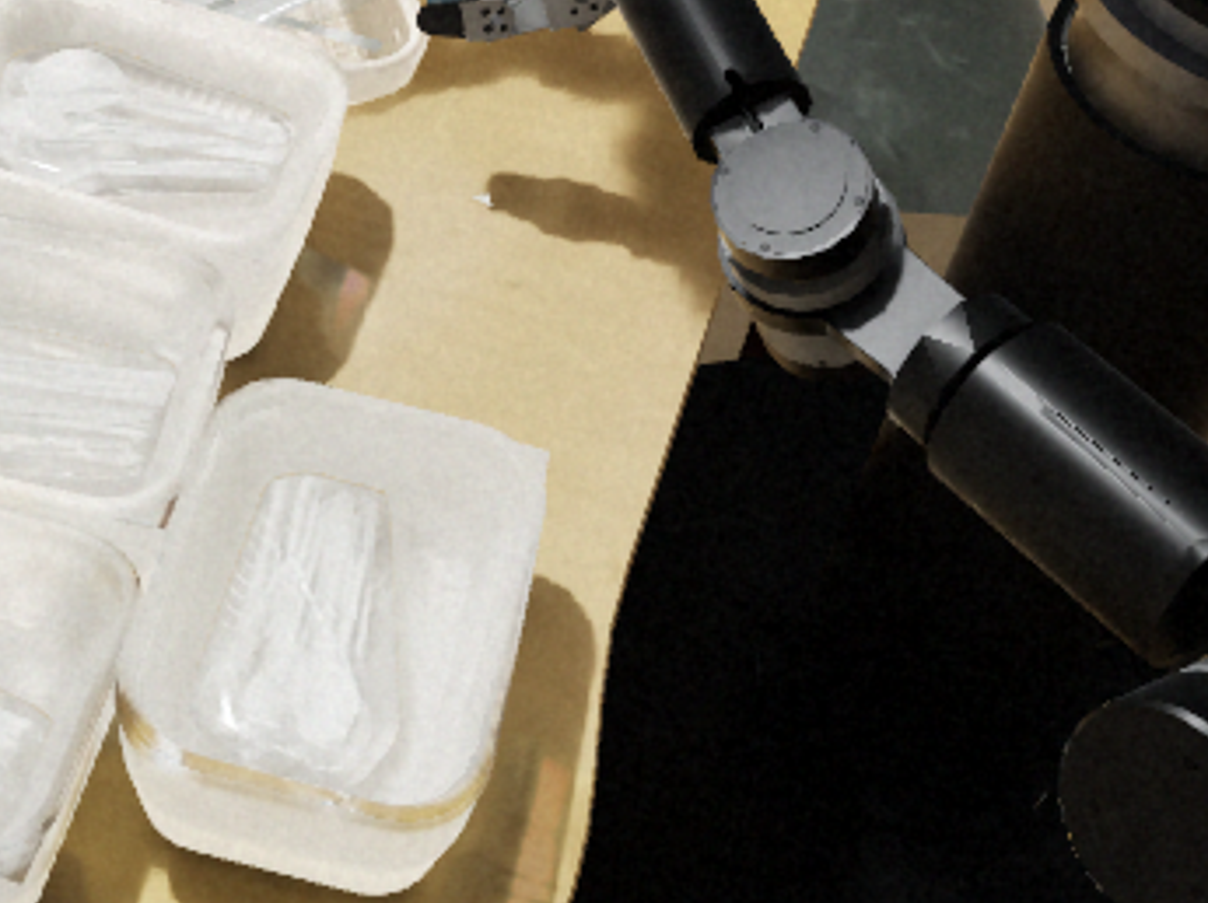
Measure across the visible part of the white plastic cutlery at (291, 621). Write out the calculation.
Actual span ≈ 7.2 cm
Edge pixels: (221, 603), (394, 649)
Span in pixels = √((394 − 221)² + (649 − 603)²) = 179 px
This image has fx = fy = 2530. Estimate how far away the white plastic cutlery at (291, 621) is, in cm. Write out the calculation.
Distance = focal length × actual span / span in pixels = 2530 × 7.2 / 179 = 101.8 cm
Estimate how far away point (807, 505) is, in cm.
165.8
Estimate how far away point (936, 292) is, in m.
0.963
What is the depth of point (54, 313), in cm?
112.6
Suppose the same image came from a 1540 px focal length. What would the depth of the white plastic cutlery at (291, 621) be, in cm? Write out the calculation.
Distance = focal length × actual span / span in pixels = 1540 × 7.2 / 179 = 61.9 cm
